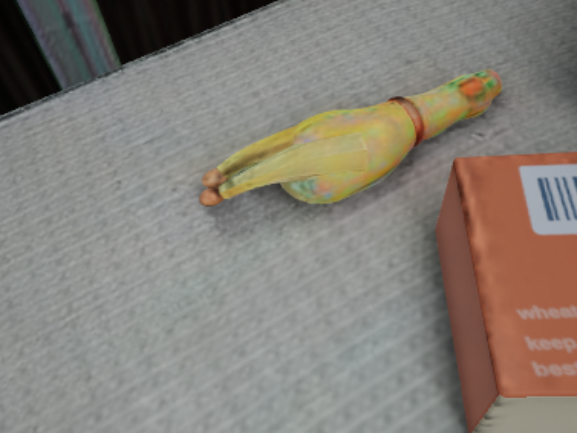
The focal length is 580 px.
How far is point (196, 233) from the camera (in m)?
0.251
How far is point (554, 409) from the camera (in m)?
0.164
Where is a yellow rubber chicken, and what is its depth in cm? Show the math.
Location: (322, 159)
Opposite edges: (337, 110), (370, 187)
Span in pixels = √((370 − 337)² + (187 − 110)²) = 84 px
True span ≈ 3.6 cm
Distance = focal length × true span / span in pixels = 580 × 3.6 / 84 = 24.9 cm
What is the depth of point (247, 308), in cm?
22.8
